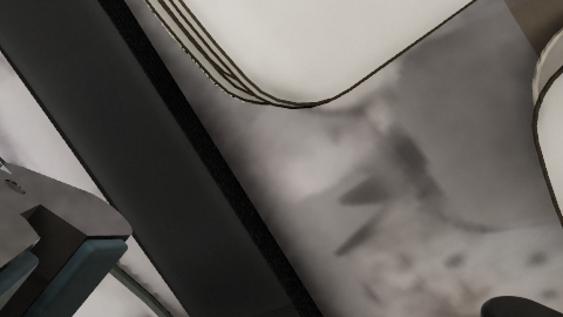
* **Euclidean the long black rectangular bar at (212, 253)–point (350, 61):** 10.9 cm
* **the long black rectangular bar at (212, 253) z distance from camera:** 26.0 cm
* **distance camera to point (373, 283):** 27.6 cm
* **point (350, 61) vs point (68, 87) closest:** point (350, 61)
